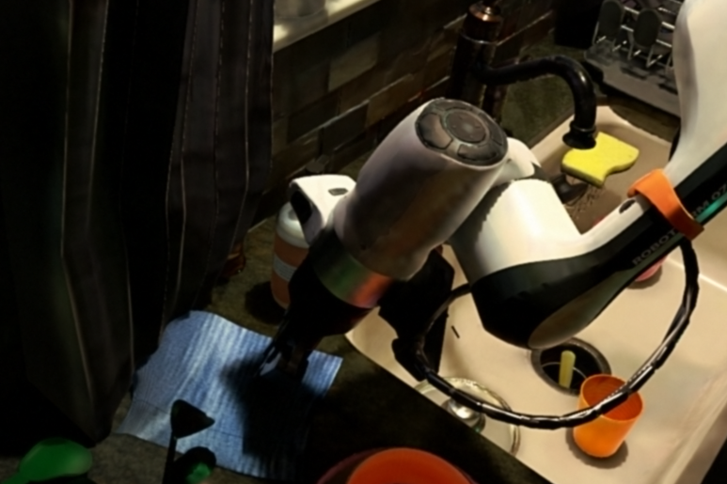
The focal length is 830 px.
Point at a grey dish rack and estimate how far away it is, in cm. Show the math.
Pixel: (659, 87)
Edge pixels: (626, 93), (662, 14)
Size in the image = √((662 − 626)² + (93 − 14)²) = 87 px
Actual size ≈ 12.9 cm
Depth = focal length × actual size / size in the image = 830 × 12.9 / 87 = 123.1 cm
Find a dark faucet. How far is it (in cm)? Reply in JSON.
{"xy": [482, 23], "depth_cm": 100.6}
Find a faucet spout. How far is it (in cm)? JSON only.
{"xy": [480, 70], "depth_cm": 103.2}
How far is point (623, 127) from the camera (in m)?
1.347
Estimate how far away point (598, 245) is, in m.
0.607
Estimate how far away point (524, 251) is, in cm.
62.5
